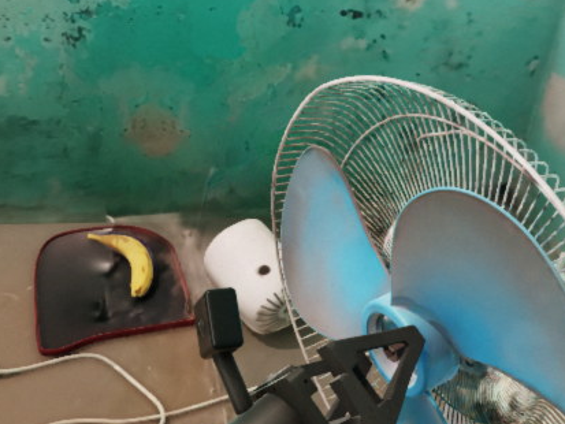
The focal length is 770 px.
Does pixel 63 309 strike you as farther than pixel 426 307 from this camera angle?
Yes

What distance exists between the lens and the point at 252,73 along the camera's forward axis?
114.6 cm

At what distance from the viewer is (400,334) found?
52.7cm

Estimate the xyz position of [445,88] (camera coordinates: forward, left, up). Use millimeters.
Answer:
(1226, -261, 199)

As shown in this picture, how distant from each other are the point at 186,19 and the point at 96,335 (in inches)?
17.88

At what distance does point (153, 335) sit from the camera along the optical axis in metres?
1.04

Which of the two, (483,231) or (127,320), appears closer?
(483,231)

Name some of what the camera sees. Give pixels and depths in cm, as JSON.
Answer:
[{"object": "yellow banana", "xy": [123, 246], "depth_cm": 114.5}, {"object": "blue fan blade", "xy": [494, 266], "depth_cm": 46.8}, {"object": "white back wire guard", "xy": [483, 371], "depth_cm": 59.6}]

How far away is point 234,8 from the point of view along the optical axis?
3.555 ft

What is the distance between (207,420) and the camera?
0.93 meters

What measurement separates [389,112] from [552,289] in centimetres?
82.4

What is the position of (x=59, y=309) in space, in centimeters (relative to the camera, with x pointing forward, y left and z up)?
(105.2, 30.6, -13.4)

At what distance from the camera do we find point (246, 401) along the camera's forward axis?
52.1 centimetres

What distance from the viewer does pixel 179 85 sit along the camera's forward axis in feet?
3.72

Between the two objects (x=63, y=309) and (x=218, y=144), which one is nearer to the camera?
(x=63, y=309)

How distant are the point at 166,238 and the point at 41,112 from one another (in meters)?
0.27

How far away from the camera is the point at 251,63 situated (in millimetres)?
1137

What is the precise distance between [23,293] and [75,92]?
0.977 feet
